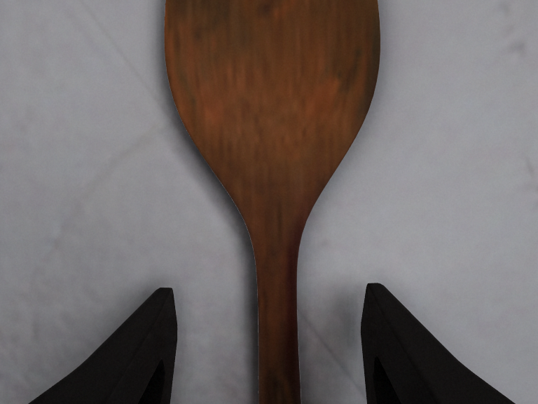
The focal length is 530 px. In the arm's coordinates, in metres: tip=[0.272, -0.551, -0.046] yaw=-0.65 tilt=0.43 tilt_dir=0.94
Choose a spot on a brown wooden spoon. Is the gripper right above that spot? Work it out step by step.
Brown wooden spoon: at (306, 64)
Going straight down, the gripper lands at: (268, 300)
Gap right in the picture ≈ 0.008 m
Gap up in the picture ≈ 0.051 m
Picture right, in the arm's axes = (cos(yaw), sin(yaw)) = (cos(-0.65), sin(-0.65)) = (0.796, -0.605)
Picture up, in the arm's axes = (-sin(yaw), cos(yaw)) = (0.605, 0.796)
Move = gap right · picture right + gap up · picture up = 0.008 · (0.796, -0.605) + 0.051 · (0.605, 0.796) = (0.037, 0.036) m
Target = tip + move = (0.272, -0.551) + (0.037, 0.036) = (0.309, -0.515) m
Distance to move = √(0.037² + 0.036²) = 0.052 m
Lined up (within 0.02 m)? 0.052 ≥ 0.02, so no
